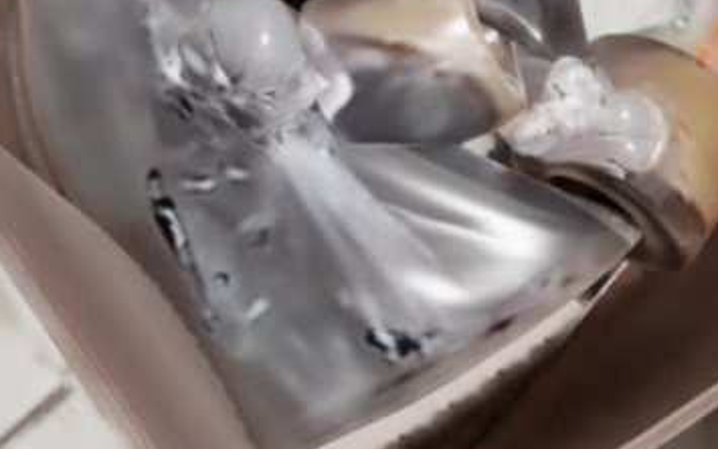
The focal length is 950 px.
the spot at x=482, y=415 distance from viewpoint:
20 inches.
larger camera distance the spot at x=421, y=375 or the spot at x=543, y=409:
The spot at x=543, y=409.
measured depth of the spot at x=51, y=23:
14 inches.
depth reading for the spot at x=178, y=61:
13 inches.
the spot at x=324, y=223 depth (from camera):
12 inches.
